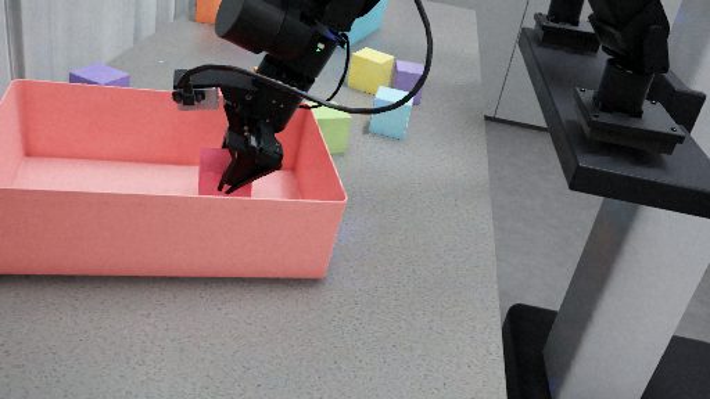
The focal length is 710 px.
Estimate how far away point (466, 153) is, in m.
1.08
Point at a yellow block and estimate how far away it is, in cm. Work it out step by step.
Location: (364, 68)
Endpoints: (364, 92), (375, 49)
Span in pixels = sqrt((375 - 364)**2 + (92 - 49)**2) = 44 px
True span ~ 7.9 cm
Depth = focal length * true span / span in pixels = 710 * 7.9 / 44 = 127.5 cm
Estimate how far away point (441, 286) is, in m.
0.76
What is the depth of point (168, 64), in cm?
118.7
